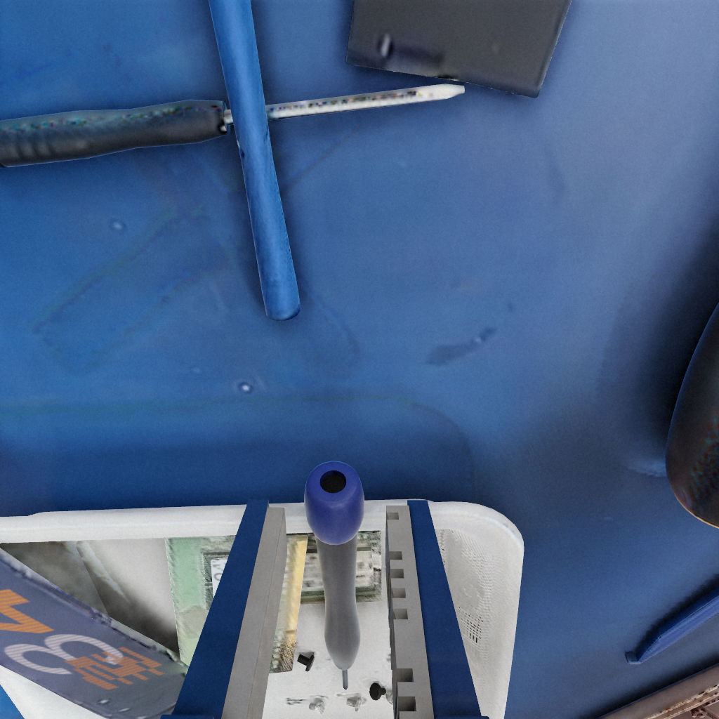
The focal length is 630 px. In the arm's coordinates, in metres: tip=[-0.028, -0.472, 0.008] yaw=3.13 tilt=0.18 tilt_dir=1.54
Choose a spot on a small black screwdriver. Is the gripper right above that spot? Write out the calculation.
Small black screwdriver: pixel (53, 130)
Spot straight below the gripper: (339, 496)
Gap right in the picture: about -0.044 m
Gap up in the picture: about 0.064 m
Picture right, in the arm's axes = (cos(yaw), sin(yaw)) = (cos(3.13), sin(3.13)) = (-1.000, 0.012)
Picture up, in the arm's axes = (-sin(yaw), cos(yaw)) = (-0.012, -1.000)
Move = gap right * picture right + gap up * picture up = -0.044 * (-1.000, 0.012) + 0.064 * (-0.012, -1.000) = (0.043, -0.065) m
Target = tip + move = (-0.028, -0.472) + (0.043, -0.065) = (0.015, -0.537) m
Distance to move = sqrt(0.043^2 + (-0.065)^2) = 0.078 m
Lined up (within 0.02 m)? 0.078 >= 0.02, so no
